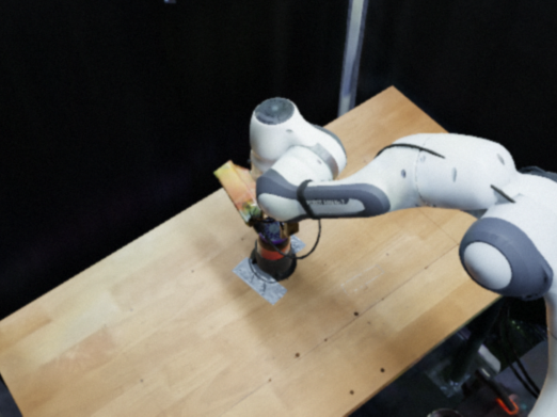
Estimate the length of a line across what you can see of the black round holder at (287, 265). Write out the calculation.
Actual size ≈ 10.4 cm
Opposite edges: (251, 252), (292, 273)
Size in pixels = √((292 - 251)² + (273 - 252)²) = 46 px
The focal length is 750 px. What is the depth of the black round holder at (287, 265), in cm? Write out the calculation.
Depth = focal length × actual size / size in pixels = 750 × 10.4 / 46 = 169.6 cm
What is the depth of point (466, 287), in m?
1.639
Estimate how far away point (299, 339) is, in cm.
157.8
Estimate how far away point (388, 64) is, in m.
2.042
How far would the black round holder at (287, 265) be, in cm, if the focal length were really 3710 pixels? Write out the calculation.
Depth = focal length × actual size / size in pixels = 3710 × 10.4 / 46 = 838.8 cm
